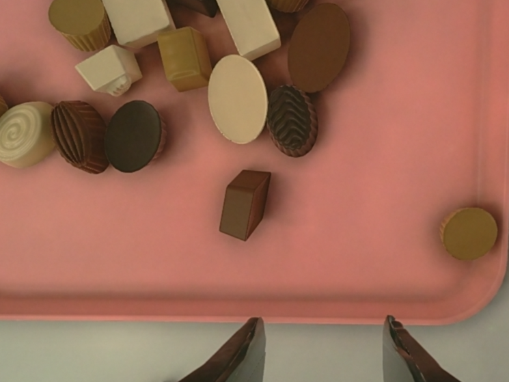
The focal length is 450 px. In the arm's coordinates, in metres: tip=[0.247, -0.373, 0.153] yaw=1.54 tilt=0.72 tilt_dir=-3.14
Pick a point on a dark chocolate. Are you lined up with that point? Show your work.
Dark chocolate: at (292, 115)
Spot straight below the gripper: (336, 257)
Offset right in the image ≈ -0.020 m
Offset up in the image ≈ 0.071 m
Image right, in the arm's axes = (cos(yaw), sin(yaw)) = (cos(1.54), sin(1.54)) = (0.031, 1.000)
Image up, in the arm's axes = (-sin(yaw), cos(yaw)) = (-1.000, 0.031)
Move = offset right * image right + offset up * image up = -0.020 * (0.031, 1.000) + 0.071 * (-1.000, 0.031) = (-0.072, -0.018) m
Target = tip + move = (0.247, -0.373) + (-0.072, -0.018) = (0.175, -0.391) m
Distance to move = sqrt((-0.072)^2 + (-0.018)^2) = 0.074 m
Lined up (within 0.02 m)? 0.074 >= 0.02, so no
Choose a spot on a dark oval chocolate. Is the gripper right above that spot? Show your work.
Dark oval chocolate: at (146, 126)
Spot straight below the gripper: (336, 257)
Offset right in the image ≈ -0.092 m
Offset up in the image ≈ 0.067 m
Image right, in the arm's axes = (cos(yaw), sin(yaw)) = (cos(1.54), sin(1.54)) = (0.031, 1.000)
Image up, in the arm's axes = (-sin(yaw), cos(yaw)) = (-1.000, 0.031)
Move = offset right * image right + offset up * image up = -0.092 * (0.031, 1.000) + 0.067 * (-1.000, 0.031) = (-0.070, -0.090) m
Target = tip + move = (0.247, -0.373) + (-0.070, -0.090) = (0.177, -0.463) m
Distance to move = sqrt((-0.070)^2 + (-0.090)^2) = 0.114 m
Lined up (within 0.02 m)? 0.114 >= 0.02, so no
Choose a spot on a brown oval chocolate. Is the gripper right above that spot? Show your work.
Brown oval chocolate: at (326, 46)
Spot straight below the gripper: (336, 257)
Offset right in the image ≈ -0.004 m
Offset up in the image ≈ 0.104 m
Image right, in the arm's axes = (cos(yaw), sin(yaw)) = (cos(1.54), sin(1.54)) = (0.031, 1.000)
Image up, in the arm's axes = (-sin(yaw), cos(yaw)) = (-1.000, 0.031)
Move = offset right * image right + offset up * image up = -0.004 * (0.031, 1.000) + 0.104 * (-1.000, 0.031) = (-0.104, -0.001) m
Target = tip + move = (0.247, -0.373) + (-0.104, -0.001) = (0.143, -0.374) m
Distance to move = sqrt((-0.104)^2 + (-0.001)^2) = 0.104 m
Lined up (within 0.02 m)? 0.104 >= 0.02, so no
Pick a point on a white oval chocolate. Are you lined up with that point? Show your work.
White oval chocolate: at (244, 83)
Spot straight below the gripper: (336, 257)
Offset right in the image ≈ -0.044 m
Offset up in the image ≈ 0.087 m
Image right, in the arm's axes = (cos(yaw), sin(yaw)) = (cos(1.54), sin(1.54)) = (0.031, 1.000)
Image up, in the arm's axes = (-sin(yaw), cos(yaw)) = (-1.000, 0.031)
Move = offset right * image right + offset up * image up = -0.044 * (0.031, 1.000) + 0.087 * (-1.000, 0.031) = (-0.088, -0.041) m
Target = tip + move = (0.247, -0.373) + (-0.088, -0.041) = (0.159, -0.414) m
Distance to move = sqrt((-0.088)^2 + (-0.041)^2) = 0.097 m
Lined up (within 0.02 m)? 0.097 >= 0.02, so no
